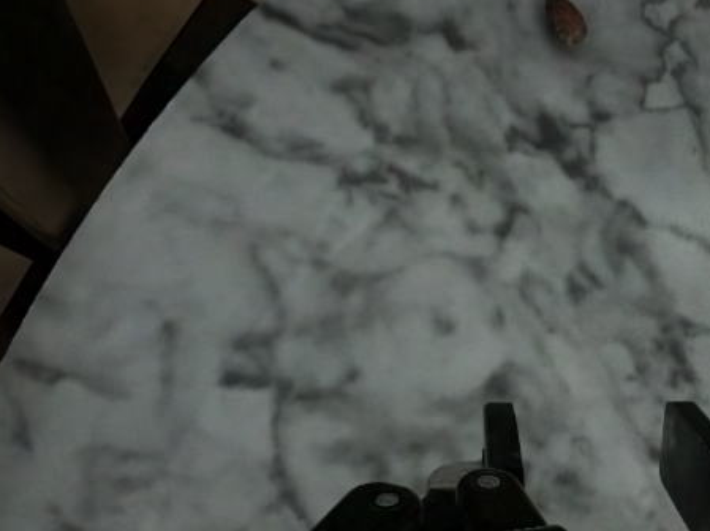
**Question:** How far the fingers are from the almond, in m?
**Answer:** 0.170 m away.

**Question:** How far the fingers are from the spot at pixel 400,60, in m?
**Answer:** 0.158 m away.

